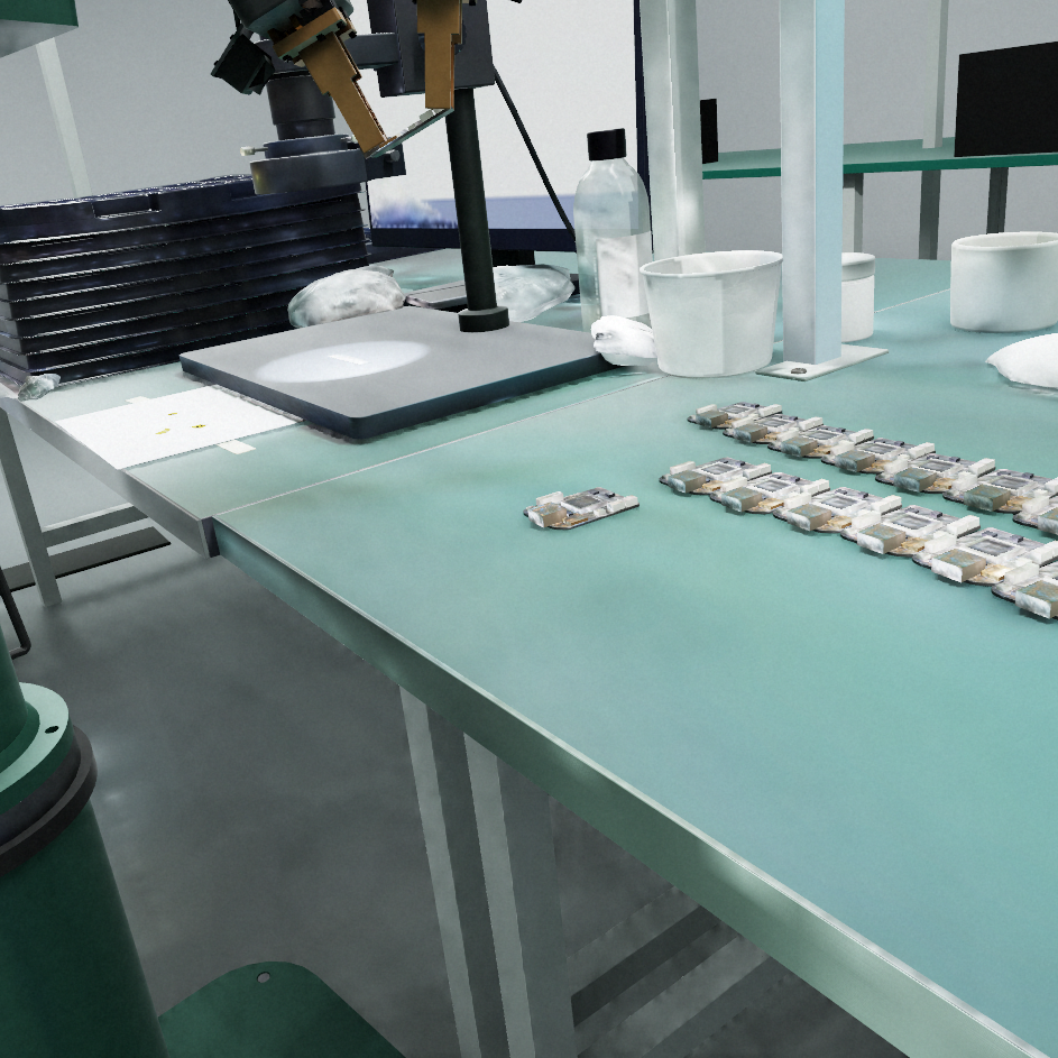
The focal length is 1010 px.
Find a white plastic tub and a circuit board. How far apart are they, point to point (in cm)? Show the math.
White plastic tub: pixel (736, 295), depth ≈ 73.2 cm
Circuit board: pixel (603, 504), depth ≈ 53.0 cm
Difference in the image plane ≈ 19.4 cm
Depth difference = 73.2 - 53.0 = 20.2 cm
Straight-line distance = √(difference in the image plane² + depth difference²) = √(19.4² + 20.2²) = 28.0 cm
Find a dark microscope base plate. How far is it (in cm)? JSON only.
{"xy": [393, 364], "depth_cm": 85.0}
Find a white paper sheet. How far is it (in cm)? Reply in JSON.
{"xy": [203, 420], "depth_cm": 80.6}
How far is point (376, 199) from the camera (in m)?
1.393
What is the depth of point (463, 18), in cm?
85.0
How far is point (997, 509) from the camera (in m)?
0.471
